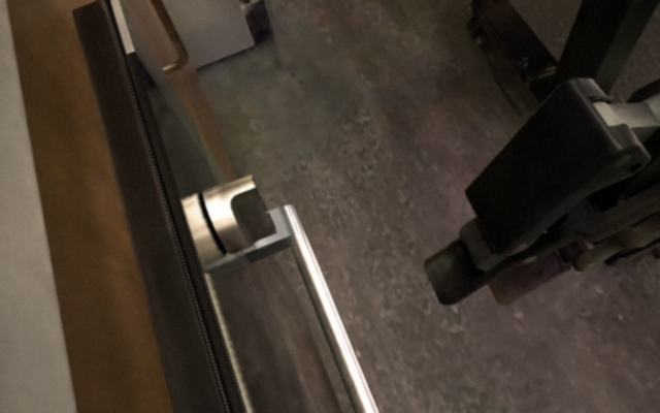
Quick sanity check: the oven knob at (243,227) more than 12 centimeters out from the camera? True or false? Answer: true
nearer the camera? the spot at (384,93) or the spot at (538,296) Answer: The spot at (538,296), I think.
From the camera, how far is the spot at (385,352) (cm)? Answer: Close to 92.0 centimeters.
